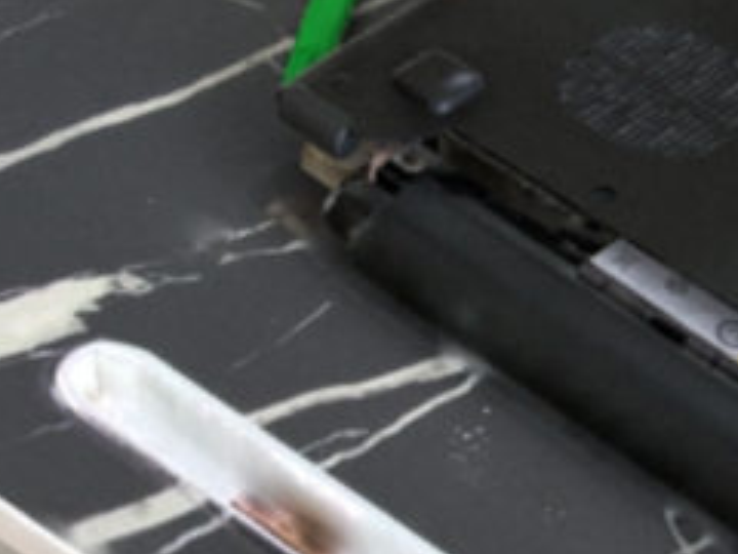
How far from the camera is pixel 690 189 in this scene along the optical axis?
1059mm

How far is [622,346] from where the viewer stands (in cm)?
103.8

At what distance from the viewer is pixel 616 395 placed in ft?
3.382

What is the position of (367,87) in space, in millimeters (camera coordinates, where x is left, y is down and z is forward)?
(0, -46, 1086)

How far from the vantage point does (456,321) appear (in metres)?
1.058

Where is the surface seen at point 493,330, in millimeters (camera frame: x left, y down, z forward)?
(-29, 13, 1051)

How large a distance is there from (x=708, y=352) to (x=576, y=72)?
9.3 centimetres

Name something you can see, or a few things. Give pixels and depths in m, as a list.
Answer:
- green plastic spudger (327,4): 1.153 m

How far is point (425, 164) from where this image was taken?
1.085m

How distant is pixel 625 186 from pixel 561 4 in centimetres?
7.1

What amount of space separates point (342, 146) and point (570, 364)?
0.271ft

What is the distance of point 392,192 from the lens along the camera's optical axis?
108.3 centimetres

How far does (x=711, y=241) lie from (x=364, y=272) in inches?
3.41

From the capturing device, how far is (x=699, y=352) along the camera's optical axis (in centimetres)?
103.4

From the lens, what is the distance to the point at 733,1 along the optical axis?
3.652 feet
